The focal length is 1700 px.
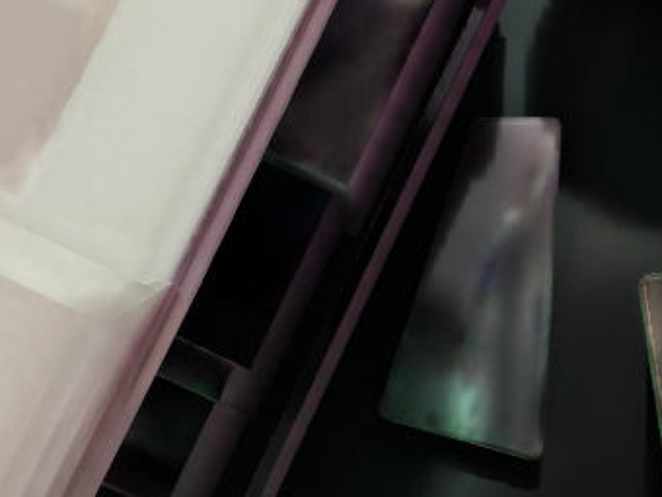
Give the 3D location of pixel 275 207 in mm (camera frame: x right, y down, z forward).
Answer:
(-9, -7, 293)

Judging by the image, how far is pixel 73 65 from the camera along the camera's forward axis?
0.200 meters

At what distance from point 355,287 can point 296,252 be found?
0.042 ft

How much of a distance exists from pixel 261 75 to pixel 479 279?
0.452 ft

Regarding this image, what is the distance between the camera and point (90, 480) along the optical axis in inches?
7.82

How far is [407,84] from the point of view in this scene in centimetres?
30.0

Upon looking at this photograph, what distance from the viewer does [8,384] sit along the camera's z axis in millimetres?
185

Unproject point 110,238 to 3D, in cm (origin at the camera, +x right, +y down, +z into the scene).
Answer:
(-2.5, -0.1, 19.5)

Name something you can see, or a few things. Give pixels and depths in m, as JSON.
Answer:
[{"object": "grey plate", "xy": [479, 340], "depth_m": 0.327}]

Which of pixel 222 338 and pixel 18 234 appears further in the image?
pixel 222 338

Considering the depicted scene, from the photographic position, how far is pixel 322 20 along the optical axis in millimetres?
214

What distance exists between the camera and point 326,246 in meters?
0.318

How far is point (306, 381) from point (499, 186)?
6.3 cm

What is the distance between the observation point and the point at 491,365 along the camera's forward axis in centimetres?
32.5

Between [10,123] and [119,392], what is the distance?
0.034m

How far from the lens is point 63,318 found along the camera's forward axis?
0.187 metres

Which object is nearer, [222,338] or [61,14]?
[61,14]

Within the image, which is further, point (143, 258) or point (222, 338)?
point (222, 338)
